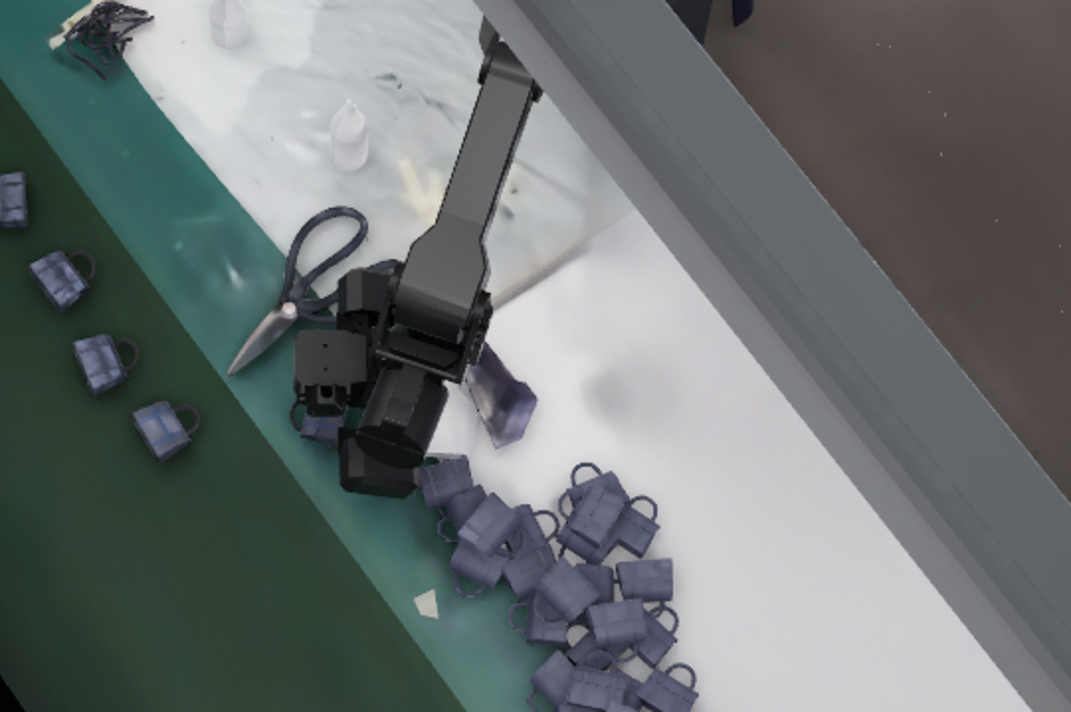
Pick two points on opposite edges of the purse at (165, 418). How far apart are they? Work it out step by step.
True size: about 4.5 cm
Edges: (156, 401), (182, 446)
Size in pixels = sqrt((182 - 156)^2 + (446 - 401)^2) = 52 px
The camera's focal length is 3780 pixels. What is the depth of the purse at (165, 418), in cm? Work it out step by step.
Distance = focal length * true size / size in pixels = 3780 * 4.5 / 52 = 327.1 cm
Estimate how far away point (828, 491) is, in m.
3.141
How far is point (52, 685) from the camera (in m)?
3.049
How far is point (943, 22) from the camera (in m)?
4.158
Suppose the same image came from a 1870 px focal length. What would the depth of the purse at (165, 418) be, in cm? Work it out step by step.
Distance = focal length * true size / size in pixels = 1870 * 4.5 / 52 = 161.8 cm
